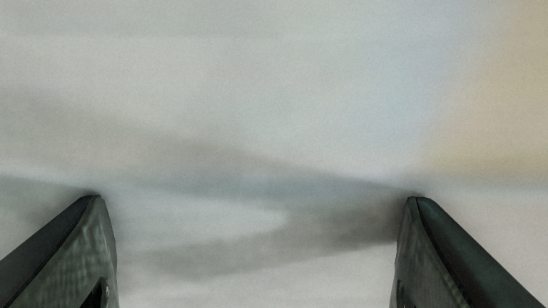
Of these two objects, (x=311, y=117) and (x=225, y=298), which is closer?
(x=311, y=117)

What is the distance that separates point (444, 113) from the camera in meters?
0.077

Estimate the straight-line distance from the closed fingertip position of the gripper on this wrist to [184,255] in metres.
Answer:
0.017

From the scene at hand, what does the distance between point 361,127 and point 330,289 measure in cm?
4.2

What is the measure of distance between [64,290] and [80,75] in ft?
0.086

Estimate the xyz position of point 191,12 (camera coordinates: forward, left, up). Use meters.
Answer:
(0.065, 0.009, 0.016)

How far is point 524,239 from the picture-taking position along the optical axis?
9.7 centimetres

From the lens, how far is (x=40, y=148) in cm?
8.1

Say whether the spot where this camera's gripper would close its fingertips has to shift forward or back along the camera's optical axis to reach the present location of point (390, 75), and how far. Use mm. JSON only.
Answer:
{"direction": "back", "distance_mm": 18}

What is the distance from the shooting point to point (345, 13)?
0.215 ft

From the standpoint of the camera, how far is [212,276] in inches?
4.16

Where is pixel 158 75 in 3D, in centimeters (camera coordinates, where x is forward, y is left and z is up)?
(7.2, 1.4, 1.0)

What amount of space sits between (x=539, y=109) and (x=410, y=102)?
17 mm

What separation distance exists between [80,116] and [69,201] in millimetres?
19

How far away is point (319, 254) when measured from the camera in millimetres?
101

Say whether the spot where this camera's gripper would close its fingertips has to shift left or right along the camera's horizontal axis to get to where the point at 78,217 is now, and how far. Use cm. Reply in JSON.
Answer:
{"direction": "left", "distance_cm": 2.3}

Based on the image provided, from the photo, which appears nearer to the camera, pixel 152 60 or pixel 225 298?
pixel 152 60

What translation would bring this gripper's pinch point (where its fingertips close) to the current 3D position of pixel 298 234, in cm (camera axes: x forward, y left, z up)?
(0.6, -0.8, -0.1)

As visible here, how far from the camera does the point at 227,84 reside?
0.240ft

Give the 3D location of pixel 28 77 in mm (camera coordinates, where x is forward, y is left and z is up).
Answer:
(72, 30, 10)

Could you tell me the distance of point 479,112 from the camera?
7.7cm

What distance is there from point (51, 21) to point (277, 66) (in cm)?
2.7

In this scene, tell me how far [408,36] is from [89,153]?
0.046 metres

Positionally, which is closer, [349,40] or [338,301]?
[349,40]

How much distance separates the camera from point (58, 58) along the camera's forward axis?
0.230ft
